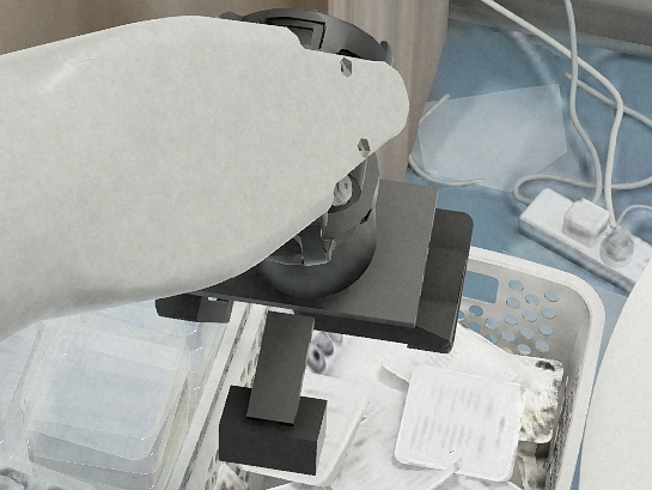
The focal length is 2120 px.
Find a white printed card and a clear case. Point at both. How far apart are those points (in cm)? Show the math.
White printed card: pixel (440, 404), depth ≈ 116.8 cm
Clear case: pixel (65, 381), depth ≈ 110.0 cm
Difference in the image plane ≈ 19.7 cm
Depth difference = 116.8 - 110.0 = 6.8 cm
Straight-line distance = √(difference in the image plane² + depth difference²) = √(19.7² + 6.8²) = 20.8 cm
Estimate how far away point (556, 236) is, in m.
2.250
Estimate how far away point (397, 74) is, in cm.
79.8
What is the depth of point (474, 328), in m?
2.208
